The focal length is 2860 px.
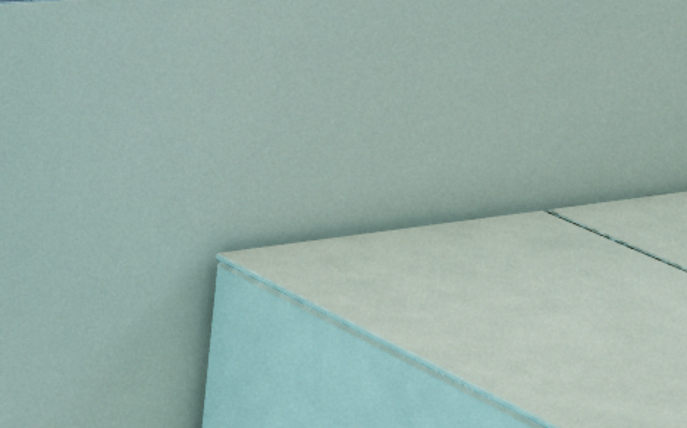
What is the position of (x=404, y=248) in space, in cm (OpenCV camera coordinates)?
(3.5, 2.0, 165.1)

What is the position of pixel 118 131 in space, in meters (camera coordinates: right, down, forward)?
(-0.122, -0.045, 1.548)

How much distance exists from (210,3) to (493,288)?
0.735 ft

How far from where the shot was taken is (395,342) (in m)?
1.49

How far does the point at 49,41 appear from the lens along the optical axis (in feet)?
4.93

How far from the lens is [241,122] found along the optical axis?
5.249 ft

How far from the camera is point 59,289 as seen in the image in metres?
1.55

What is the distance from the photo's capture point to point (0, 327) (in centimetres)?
153.7

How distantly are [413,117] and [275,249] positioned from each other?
0.410ft

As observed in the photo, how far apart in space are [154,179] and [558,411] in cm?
28.8

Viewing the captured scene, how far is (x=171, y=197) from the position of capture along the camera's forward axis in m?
1.58

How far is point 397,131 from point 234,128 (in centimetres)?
12.0

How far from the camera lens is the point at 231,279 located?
5.236ft

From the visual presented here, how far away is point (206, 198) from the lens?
160.0 cm

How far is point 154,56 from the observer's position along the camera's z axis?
5.081 feet

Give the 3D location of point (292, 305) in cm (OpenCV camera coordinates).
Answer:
(-2.8, 5.0, 155.3)
